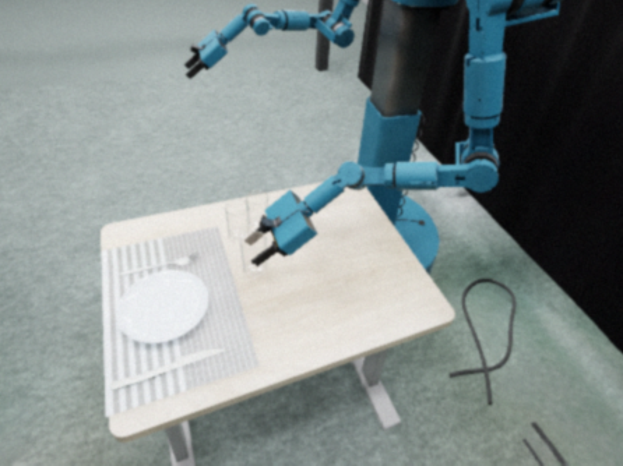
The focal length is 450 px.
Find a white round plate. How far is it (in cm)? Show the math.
Location: (158, 310)
Endpoints: (117, 306), (206, 306)
Size in pixels = 206 − 117 = 89 px
Actual size ≈ 20.0 cm
Distance = focal length × actual size ÷ size in pixels = 450 × 20.0 ÷ 89 = 101.1 cm
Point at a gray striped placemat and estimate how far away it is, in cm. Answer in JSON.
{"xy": [222, 328], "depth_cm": 104.1}
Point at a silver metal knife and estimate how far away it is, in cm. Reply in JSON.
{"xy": [187, 359], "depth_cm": 97.2}
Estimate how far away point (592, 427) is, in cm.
155.0
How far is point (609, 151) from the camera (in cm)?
144.2
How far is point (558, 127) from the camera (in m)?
1.611
